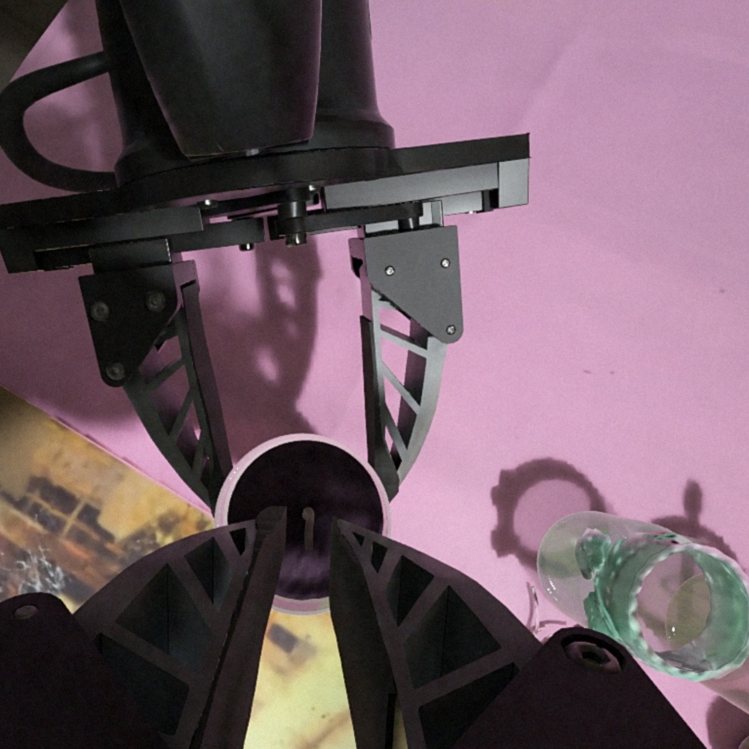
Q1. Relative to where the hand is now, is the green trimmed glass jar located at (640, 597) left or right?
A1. Right

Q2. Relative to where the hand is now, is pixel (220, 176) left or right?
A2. Left

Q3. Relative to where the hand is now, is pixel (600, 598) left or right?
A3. Right

